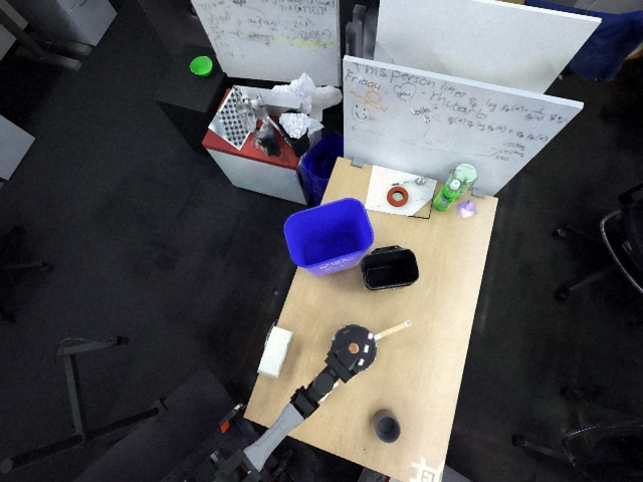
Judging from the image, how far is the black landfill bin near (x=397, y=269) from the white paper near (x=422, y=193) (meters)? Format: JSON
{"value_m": 0.38}
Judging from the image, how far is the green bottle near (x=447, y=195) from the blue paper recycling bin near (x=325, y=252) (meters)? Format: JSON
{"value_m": 0.54}
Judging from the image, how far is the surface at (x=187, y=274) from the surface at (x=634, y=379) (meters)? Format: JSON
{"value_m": 2.73}
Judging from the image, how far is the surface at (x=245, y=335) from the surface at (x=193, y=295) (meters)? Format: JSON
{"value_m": 0.44}
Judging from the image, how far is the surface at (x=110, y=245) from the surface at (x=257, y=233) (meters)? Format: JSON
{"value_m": 1.05}
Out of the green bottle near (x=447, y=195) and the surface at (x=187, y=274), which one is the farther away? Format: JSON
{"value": "surface at (x=187, y=274)"}
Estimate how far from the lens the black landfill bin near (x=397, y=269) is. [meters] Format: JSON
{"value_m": 1.31}
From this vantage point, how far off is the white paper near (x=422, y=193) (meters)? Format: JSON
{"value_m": 1.45}
